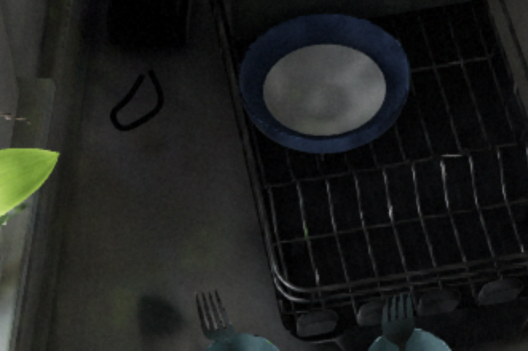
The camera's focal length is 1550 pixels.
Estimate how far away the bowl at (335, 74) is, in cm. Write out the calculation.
Actual size: about 12.9 cm
Edge pixels: (263, 90), (386, 90)
Size in pixels = 386 - 263 = 123 px
Distance = focal length * actual size / size in pixels = 1550 * 12.9 / 123 = 162.6 cm
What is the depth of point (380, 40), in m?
1.67
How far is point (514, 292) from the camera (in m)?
1.48
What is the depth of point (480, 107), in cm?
170.0
